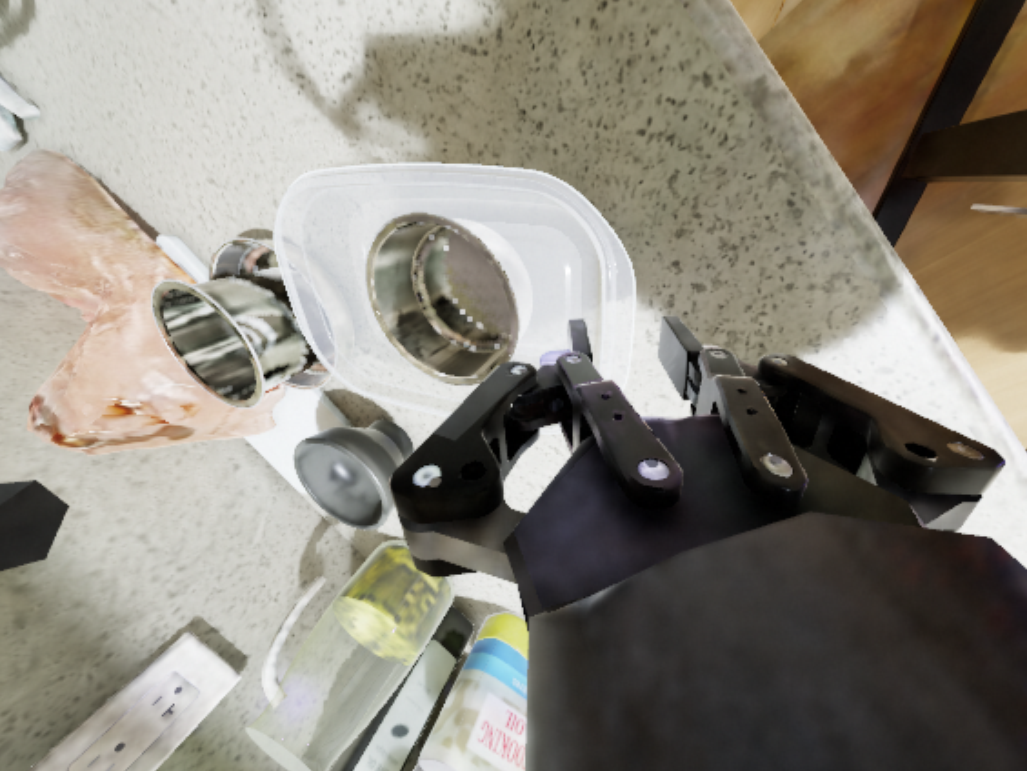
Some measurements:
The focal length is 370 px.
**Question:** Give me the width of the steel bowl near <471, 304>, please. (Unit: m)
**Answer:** 0.112 m

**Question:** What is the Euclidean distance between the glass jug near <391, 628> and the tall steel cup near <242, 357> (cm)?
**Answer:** 29.4 cm

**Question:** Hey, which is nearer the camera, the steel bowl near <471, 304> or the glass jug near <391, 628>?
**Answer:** the steel bowl

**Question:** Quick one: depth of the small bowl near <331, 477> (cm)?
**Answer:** 35.0 cm

